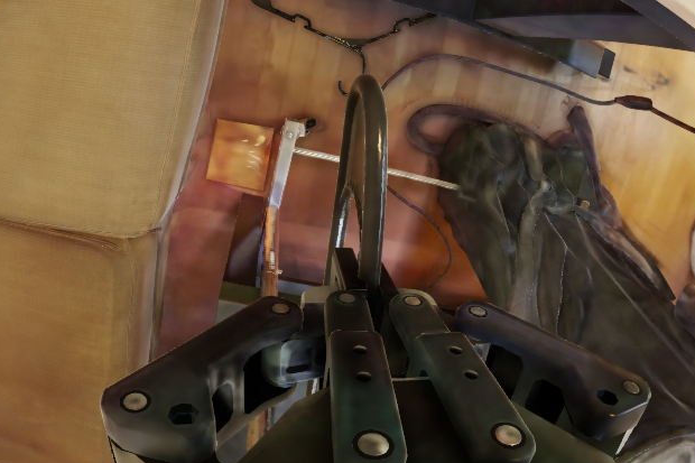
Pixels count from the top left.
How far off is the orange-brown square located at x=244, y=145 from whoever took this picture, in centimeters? Its depth is about 94.1 cm.
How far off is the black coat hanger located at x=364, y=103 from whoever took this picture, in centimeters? Its depth is about 13.0 cm.
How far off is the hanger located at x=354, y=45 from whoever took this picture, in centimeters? Its depth is about 87.7 cm.
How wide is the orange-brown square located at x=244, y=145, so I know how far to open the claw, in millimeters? About 122 mm across.
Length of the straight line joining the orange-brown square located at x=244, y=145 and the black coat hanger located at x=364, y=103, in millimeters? Around 836 mm.
